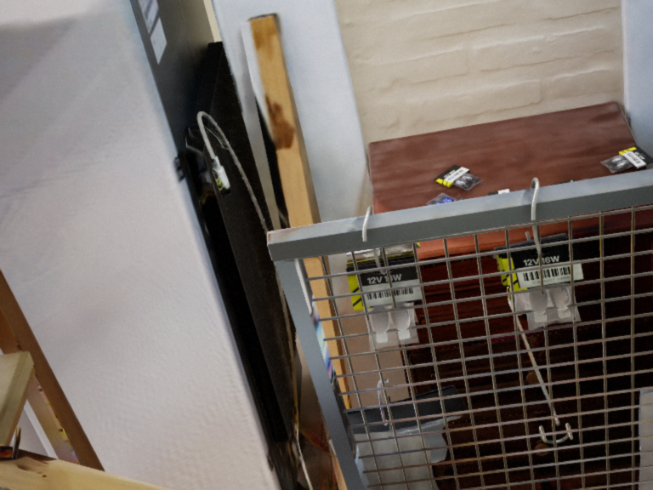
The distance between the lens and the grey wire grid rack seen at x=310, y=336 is 0.91 meters.
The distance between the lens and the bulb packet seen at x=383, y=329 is 0.91 meters.
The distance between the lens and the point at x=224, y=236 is 2.04 meters.
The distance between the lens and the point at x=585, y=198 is 0.80 meters.
